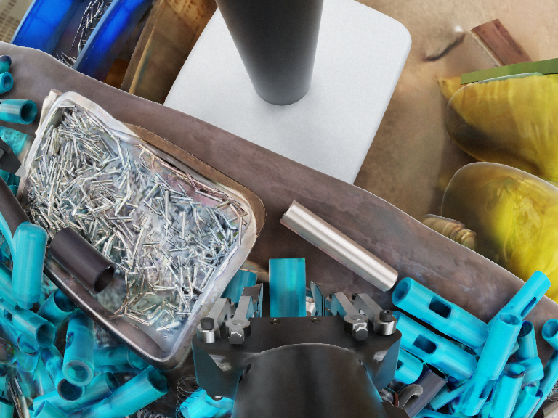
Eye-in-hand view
1. Length of the straight line joining the silver metal tube at x=362, y=258 and the blue sleeve at x=428, y=304? No need to be exact.
0.08 metres
2. Length of the straight line joining point x=206, y=178 and point x=527, y=120? No need to be exact.
0.71 metres
3. Length of the straight line joining point x=429, y=184 and point x=129, y=241? No need to be exact.
0.86 metres
4. Length of the straight line joining point x=1, y=126 and point x=123, y=186? No need to be exact.
0.27 metres
5. Identify whichever of point x=527, y=120 and the silver metal tube at x=362, y=258 lies farther from the camera.
point x=527, y=120
